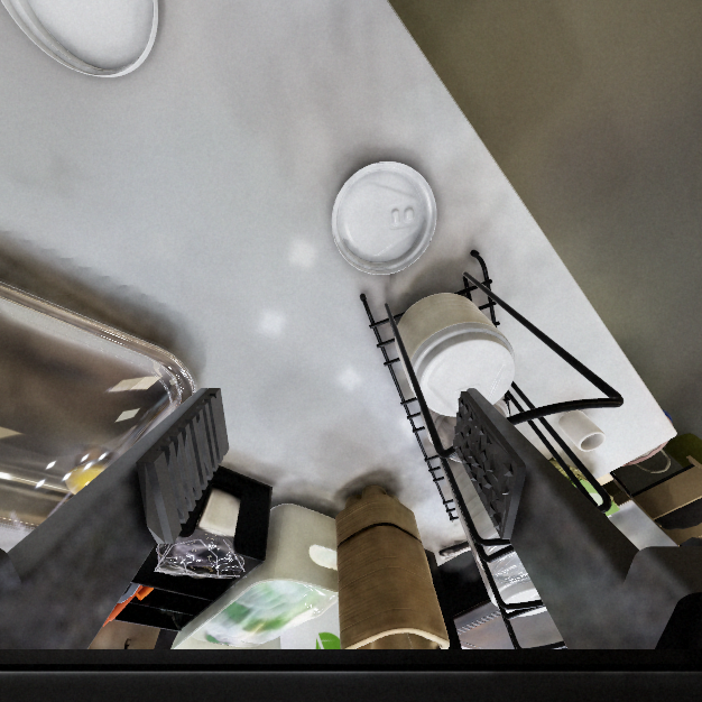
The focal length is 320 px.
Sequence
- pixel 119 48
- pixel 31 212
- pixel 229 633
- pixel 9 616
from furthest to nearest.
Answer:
pixel 229 633 > pixel 31 212 > pixel 119 48 > pixel 9 616

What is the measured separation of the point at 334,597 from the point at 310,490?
0.14m

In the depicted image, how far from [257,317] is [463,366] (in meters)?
0.21

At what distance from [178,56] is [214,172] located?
0.07 m

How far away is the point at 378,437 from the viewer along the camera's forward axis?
17.49 inches

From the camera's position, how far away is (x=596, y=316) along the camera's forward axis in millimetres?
370

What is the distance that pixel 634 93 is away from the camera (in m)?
1.13

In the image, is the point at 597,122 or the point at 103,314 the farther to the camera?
the point at 597,122

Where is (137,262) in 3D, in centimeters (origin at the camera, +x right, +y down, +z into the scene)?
(-20.0, -8.2, 29.6)

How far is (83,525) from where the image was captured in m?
0.06

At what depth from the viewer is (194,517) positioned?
372 millimetres

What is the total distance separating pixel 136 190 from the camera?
26.6cm

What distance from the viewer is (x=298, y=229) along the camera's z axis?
0.29 metres

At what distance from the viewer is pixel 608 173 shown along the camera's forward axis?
126.1cm

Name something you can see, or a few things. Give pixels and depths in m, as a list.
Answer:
- white cup lid (389, 230): 0.299 m
- black wire rack (607, 388): 0.146 m

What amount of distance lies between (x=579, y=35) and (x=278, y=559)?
5.469 ft

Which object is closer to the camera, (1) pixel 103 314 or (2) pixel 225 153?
(2) pixel 225 153

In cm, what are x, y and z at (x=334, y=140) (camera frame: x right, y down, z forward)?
(-1.3, -17.2, 26.0)
